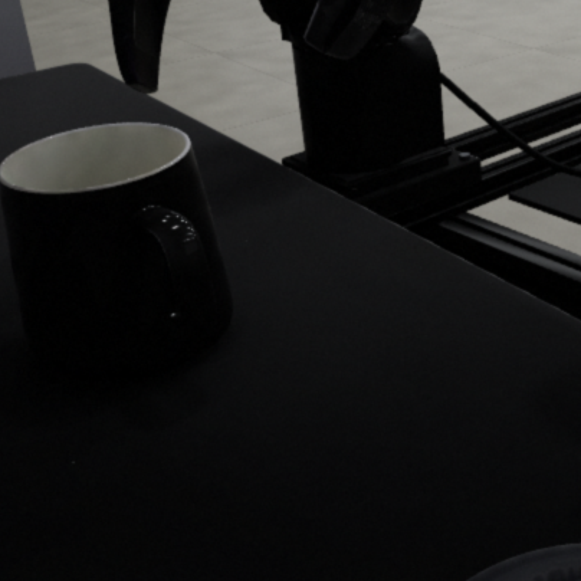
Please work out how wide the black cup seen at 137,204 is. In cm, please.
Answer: The width across the black cup seen at 137,204 works out to 8.7 centimetres.
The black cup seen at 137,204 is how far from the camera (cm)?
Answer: Seen from the camera, the black cup seen at 137,204 lies at a depth of 45.3 centimetres.
